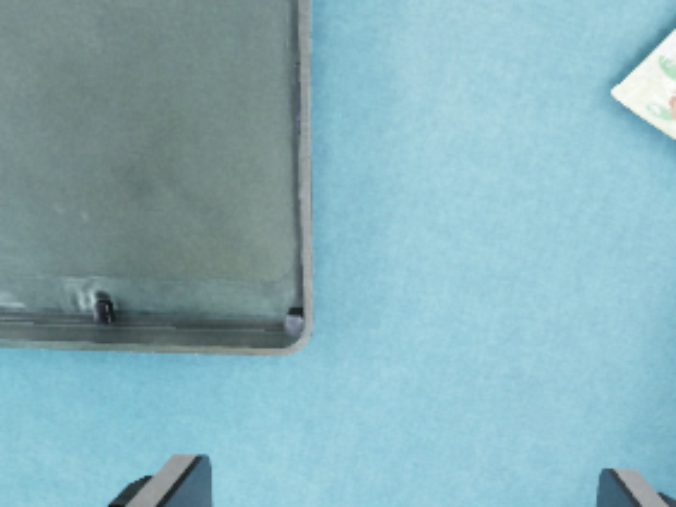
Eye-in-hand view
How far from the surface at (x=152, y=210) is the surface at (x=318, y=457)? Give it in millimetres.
approx. 194 millimetres
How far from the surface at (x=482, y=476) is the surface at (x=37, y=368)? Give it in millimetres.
approx. 309 millimetres
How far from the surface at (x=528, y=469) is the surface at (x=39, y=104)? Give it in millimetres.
approx. 379 millimetres
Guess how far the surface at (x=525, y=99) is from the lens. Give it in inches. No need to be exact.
approx. 16 inches
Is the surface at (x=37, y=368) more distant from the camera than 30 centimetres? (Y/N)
Y
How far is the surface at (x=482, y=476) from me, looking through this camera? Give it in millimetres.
approx. 451 millimetres
